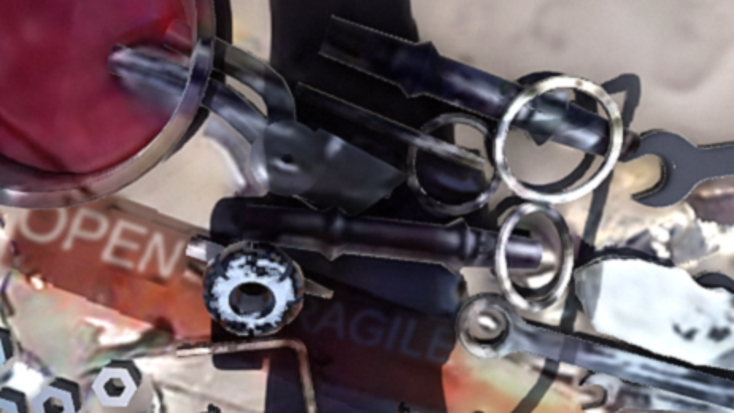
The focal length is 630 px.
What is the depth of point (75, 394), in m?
0.260
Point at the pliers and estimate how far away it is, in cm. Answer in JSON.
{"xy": [331, 170], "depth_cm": 24.4}
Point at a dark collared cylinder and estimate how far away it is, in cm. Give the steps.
Location: (356, 42)
Opposite edges: (329, 25), (505, 110)
Apparent size = sqrt((505 - 329)^2 + (110 - 25)^2) = 195 px
Physical size ≈ 7.4 cm
Depth = focal length * physical size / apparent size = 630 * 7.4 / 195 = 23.9 cm
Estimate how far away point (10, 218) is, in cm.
25.4
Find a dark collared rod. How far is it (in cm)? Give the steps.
Location: (383, 240)
Opposite edges: (243, 224), (493, 249)
Apparent size = sqrt((493 - 243)^2 + (249 - 224)^2) = 251 px
Physical size ≈ 9.7 cm
Depth = focal length * physical size / apparent size = 630 * 9.7 / 251 = 24.3 cm
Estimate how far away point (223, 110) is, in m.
0.241
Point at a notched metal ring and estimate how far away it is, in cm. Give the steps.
Location: (227, 299)
Opposite edges: (201, 288), (303, 288)
Apparent size = 303 - 201 = 102 px
Physical size ≈ 3.8 cm
Depth = focal length * physical size / apparent size = 630 * 3.8 / 102 = 23.5 cm
